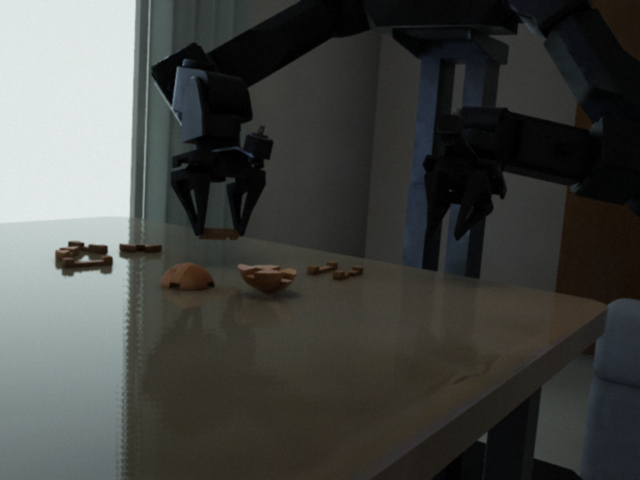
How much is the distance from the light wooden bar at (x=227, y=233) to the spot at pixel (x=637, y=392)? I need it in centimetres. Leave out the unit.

123.7

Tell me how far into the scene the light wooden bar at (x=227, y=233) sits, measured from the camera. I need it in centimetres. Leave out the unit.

91.2

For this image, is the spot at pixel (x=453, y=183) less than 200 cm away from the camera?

Yes

